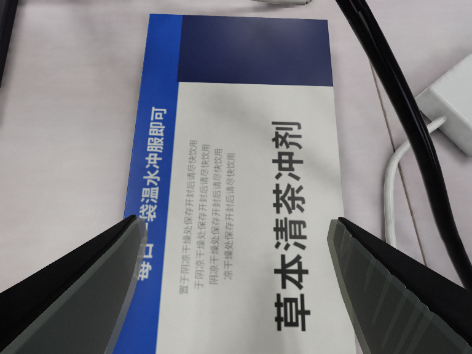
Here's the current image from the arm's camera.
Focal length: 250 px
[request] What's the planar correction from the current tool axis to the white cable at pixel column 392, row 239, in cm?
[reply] 7.8 centimeters to the right, 3.5 centimeters down
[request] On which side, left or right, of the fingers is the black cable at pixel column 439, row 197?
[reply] right
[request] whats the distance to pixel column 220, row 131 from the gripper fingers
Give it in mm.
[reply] 58 millimeters
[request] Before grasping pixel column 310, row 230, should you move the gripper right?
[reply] yes
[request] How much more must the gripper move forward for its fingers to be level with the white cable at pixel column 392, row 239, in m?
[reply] 0.036 meters
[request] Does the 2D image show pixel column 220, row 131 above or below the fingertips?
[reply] above
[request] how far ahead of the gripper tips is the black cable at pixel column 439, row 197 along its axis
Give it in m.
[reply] 0.016 meters
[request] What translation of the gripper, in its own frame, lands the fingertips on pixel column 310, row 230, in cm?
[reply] 3.2 centimeters to the right, 2.1 centimeters down, 2.5 centimeters forward
